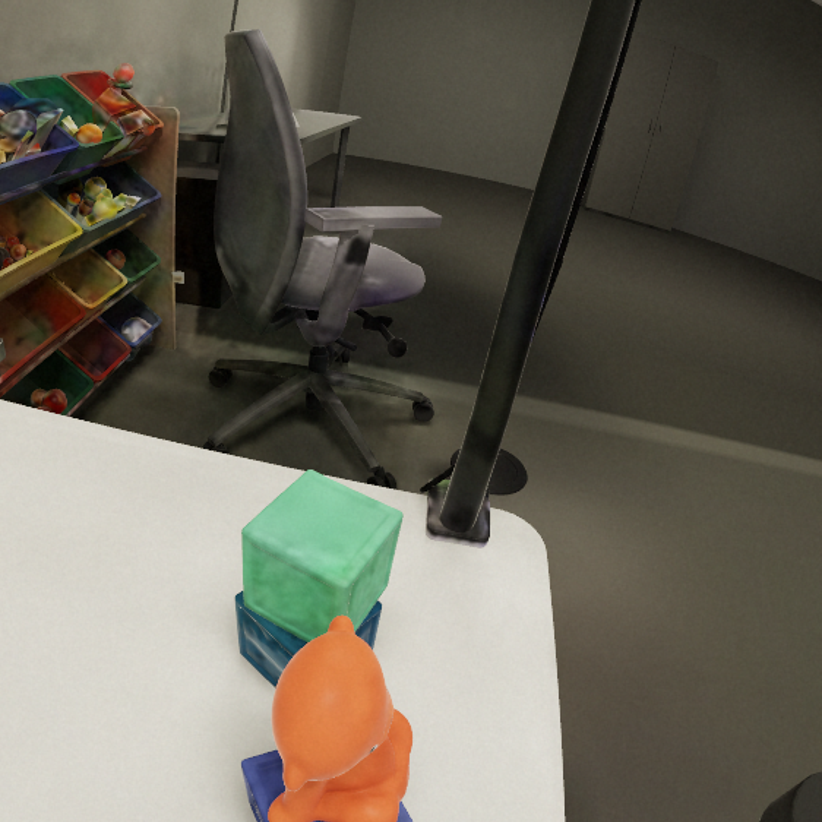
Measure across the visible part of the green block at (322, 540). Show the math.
True size ≈ 7.4 cm
Opposite edges: (282, 627), (347, 487)
Size in pixels = √((347 - 282)² + (627 - 487)²) = 154 px
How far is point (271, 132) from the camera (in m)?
1.00
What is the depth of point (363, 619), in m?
0.27
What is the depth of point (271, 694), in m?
0.28
